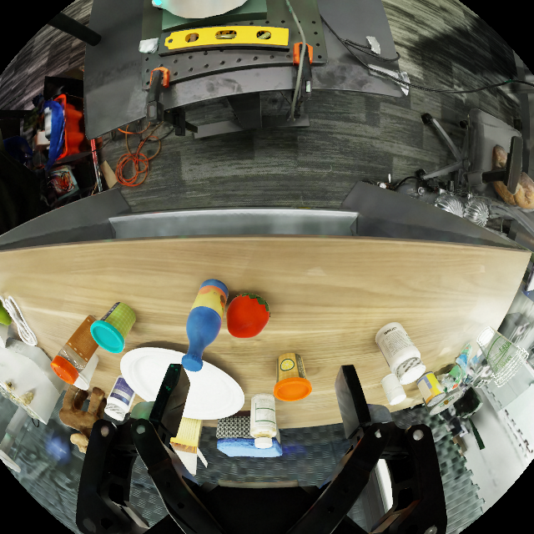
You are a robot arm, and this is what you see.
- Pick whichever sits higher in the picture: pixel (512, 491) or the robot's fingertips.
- The robot's fingertips
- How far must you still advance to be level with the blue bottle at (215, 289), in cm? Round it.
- Approx. 11 cm
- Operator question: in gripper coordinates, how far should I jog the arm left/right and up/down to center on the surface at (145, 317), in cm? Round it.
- 16 cm left / 8 cm down
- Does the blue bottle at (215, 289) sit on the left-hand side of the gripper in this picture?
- Yes
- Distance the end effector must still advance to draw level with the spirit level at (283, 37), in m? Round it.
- Approx. 0.26 m
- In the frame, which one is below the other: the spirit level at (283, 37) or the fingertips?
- The fingertips
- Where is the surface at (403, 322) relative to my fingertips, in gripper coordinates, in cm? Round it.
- 21 cm right / 10 cm down / 13 cm forward
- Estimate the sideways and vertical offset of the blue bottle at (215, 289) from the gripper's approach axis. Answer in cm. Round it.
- 5 cm left / 2 cm down
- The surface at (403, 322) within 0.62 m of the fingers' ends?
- Yes
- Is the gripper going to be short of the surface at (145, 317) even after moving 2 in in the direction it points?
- Yes
